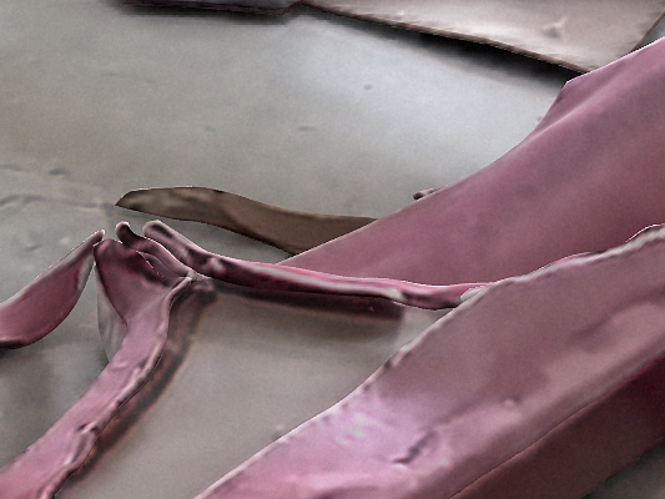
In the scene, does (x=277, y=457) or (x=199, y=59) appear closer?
(x=277, y=457)

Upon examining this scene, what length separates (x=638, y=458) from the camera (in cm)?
54.2

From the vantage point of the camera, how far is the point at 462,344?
0.52 m

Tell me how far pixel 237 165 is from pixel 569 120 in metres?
0.10

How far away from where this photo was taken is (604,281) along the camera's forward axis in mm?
538

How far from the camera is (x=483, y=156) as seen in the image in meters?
0.68

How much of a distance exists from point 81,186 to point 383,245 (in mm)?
99

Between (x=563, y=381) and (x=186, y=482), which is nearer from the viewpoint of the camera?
(x=186, y=482)

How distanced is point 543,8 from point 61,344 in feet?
0.79

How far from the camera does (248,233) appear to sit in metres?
0.63

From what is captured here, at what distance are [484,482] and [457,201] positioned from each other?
125 mm

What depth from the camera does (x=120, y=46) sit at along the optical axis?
747mm

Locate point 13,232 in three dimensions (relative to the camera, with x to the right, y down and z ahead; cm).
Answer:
(-8.1, -0.4, 63.8)

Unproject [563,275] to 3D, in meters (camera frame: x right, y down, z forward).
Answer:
(0.049, 0.005, 0.535)

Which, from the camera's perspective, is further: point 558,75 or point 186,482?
point 558,75

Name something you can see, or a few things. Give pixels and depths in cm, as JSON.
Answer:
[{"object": "brown scrap", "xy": [220, 207], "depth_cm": 63.6}]

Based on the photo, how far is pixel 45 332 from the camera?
583 mm

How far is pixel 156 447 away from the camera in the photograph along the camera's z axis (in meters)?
0.50
